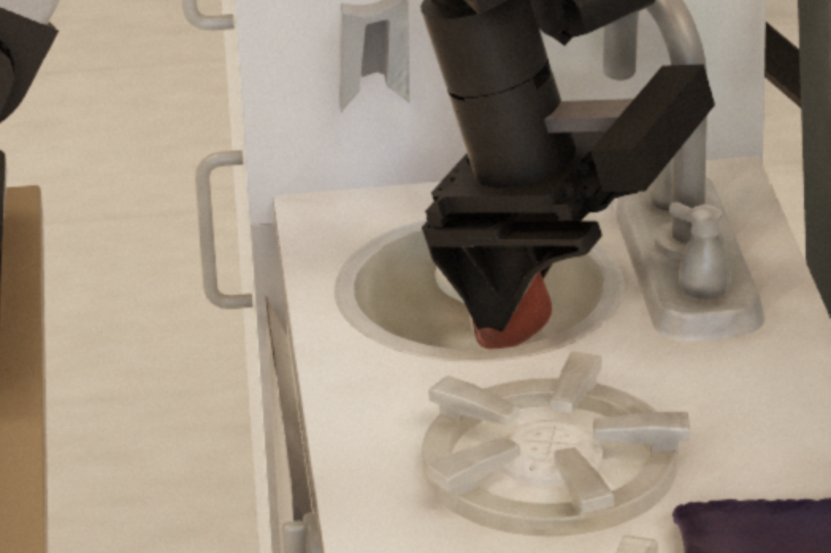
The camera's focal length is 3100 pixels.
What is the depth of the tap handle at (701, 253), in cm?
171.5
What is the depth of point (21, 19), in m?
1.474
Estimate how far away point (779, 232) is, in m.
1.785
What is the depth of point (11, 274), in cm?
158.7
